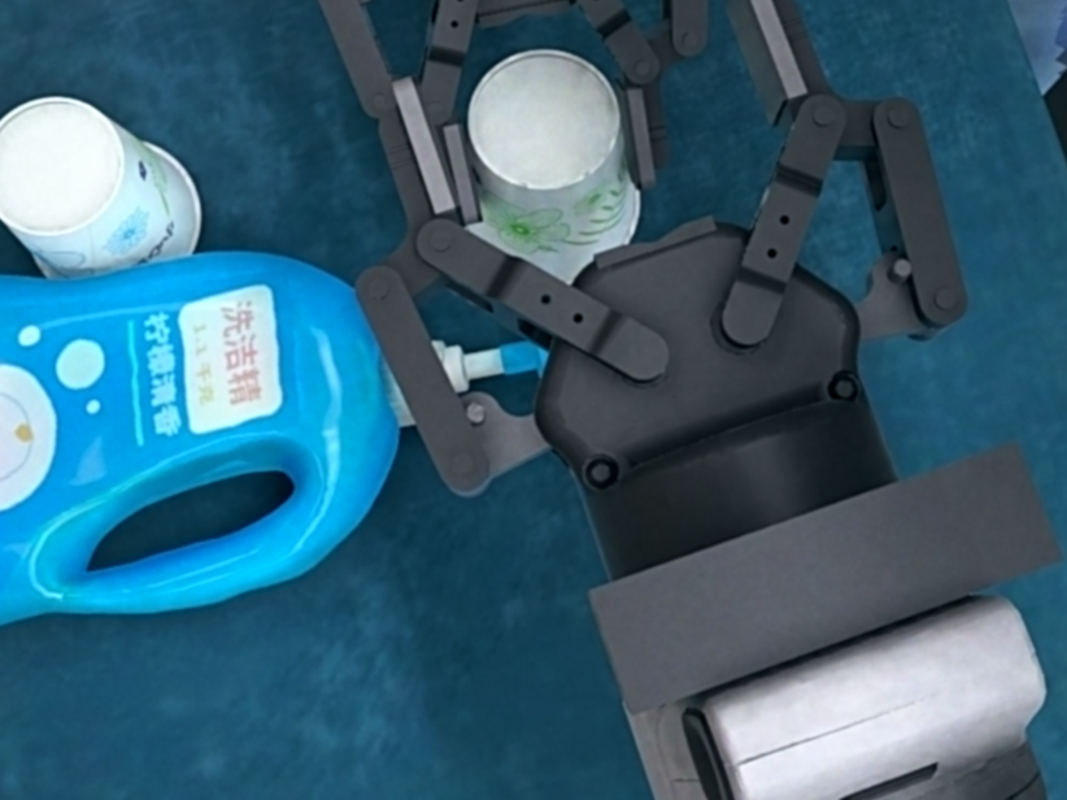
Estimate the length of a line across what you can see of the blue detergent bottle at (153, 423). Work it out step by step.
True size ≈ 13.0 cm
Endpoints: (138, 265), (172, 608)
Size in pixels = √((172 − 138)² + (608 − 265)²) = 345 px
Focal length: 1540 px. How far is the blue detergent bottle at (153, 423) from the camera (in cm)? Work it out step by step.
Depth = focal length × true size / size in pixels = 1540 × 13.0 / 345 = 58.0 cm
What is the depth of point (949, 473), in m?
0.305
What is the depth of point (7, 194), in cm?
57.0
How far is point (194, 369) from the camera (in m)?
0.576
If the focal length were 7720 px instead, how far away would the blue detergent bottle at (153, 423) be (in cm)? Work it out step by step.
Depth = focal length × true size / size in pixels = 7720 × 13.0 / 345 = 290.9 cm
